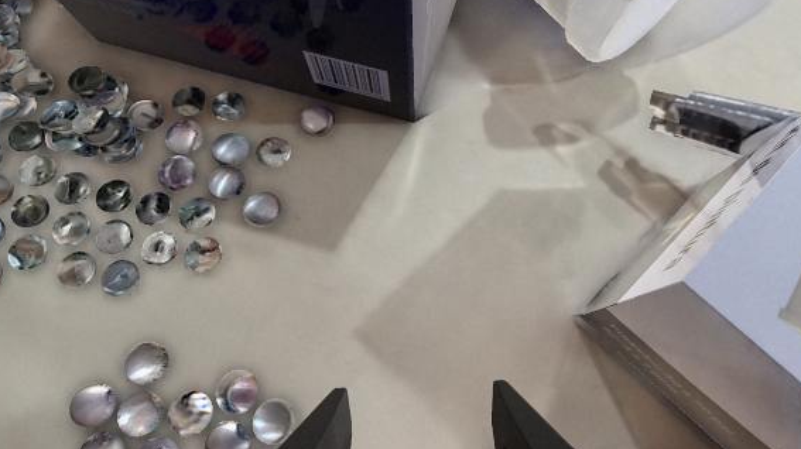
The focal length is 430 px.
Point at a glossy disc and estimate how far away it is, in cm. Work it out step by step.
Pixel: (154, 202)
Edge pixels: (135, 208), (172, 208)
Apparent size = 172 - 135 = 37 px
Physical size ≈ 2.0 cm
Depth = focal length × physical size / apparent size = 430 × 2.0 / 37 = 23.2 cm
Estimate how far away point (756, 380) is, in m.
0.15
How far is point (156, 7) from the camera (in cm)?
22.9
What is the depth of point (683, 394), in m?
0.21
